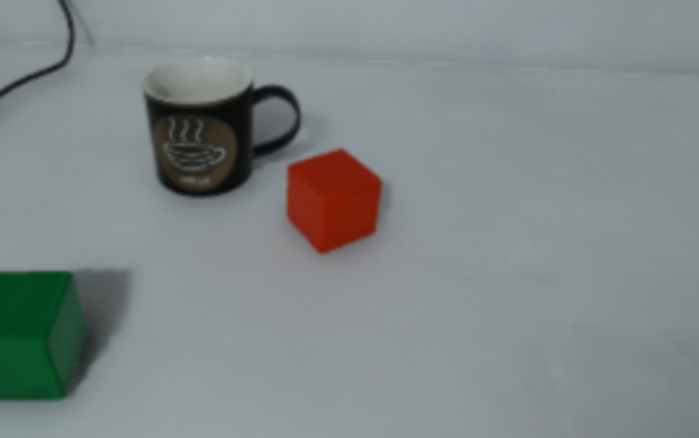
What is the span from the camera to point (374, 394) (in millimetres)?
306

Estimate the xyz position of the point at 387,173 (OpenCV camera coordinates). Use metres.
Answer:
(0.023, -0.045, 0.471)

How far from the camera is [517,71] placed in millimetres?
666

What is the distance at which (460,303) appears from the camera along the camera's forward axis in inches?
14.37

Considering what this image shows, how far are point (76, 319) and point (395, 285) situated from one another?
0.203 meters

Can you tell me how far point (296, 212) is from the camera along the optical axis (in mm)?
392

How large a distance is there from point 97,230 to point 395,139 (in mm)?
288

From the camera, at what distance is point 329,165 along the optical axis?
0.382 m

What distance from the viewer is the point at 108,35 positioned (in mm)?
637

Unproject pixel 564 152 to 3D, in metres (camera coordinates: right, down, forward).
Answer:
(0.184, -0.068, 0.525)

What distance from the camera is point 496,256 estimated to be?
1.324ft

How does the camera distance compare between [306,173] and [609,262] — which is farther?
[609,262]

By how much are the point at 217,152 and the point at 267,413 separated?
0.640 feet

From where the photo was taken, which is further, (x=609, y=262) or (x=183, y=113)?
(x=609, y=262)

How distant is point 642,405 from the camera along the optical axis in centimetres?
32.7

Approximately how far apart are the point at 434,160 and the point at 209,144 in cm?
21.1
